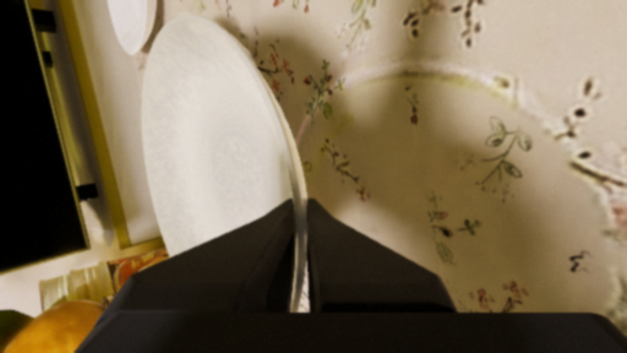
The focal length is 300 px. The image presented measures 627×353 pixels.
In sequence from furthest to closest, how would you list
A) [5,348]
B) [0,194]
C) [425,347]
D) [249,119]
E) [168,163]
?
[0,194]
[5,348]
[168,163]
[249,119]
[425,347]

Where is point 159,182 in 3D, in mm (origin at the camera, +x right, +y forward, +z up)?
(-112, 219, -4)

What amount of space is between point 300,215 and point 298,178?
12 millimetres

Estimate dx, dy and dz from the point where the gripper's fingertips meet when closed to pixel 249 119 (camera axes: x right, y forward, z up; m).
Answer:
(-0.028, 0.033, 0.044)

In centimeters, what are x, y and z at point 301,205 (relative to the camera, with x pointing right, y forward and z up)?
(-0.4, 9.8, -0.9)

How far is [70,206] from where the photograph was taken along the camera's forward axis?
389 mm

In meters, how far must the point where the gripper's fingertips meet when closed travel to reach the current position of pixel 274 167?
0.03

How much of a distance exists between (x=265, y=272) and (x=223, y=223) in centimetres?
15.1

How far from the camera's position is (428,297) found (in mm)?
41

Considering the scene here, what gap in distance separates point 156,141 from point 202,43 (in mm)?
97

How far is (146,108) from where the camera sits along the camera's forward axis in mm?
197

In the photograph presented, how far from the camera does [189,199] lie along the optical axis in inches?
8.60

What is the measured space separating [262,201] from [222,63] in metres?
0.07

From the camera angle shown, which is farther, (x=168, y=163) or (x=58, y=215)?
(x=58, y=215)

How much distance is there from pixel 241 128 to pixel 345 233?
0.11m

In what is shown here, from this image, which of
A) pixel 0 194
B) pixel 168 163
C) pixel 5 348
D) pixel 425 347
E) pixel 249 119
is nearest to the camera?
pixel 425 347

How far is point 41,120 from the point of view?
14.88 inches

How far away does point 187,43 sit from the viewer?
15.0 centimetres

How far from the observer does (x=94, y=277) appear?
38.6cm

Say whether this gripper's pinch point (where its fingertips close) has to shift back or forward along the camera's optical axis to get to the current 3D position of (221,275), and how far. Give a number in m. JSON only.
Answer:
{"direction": "back", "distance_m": 0.074}

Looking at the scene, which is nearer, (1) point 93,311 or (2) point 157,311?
(2) point 157,311

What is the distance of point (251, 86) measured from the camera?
0.452 feet

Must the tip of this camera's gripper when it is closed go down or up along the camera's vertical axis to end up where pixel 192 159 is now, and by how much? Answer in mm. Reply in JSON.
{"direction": "up", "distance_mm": 26}

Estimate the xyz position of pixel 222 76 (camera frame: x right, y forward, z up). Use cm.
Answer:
(-4.8, 15.7, 5.2)

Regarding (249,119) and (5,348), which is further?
(5,348)

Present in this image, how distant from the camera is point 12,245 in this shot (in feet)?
1.15
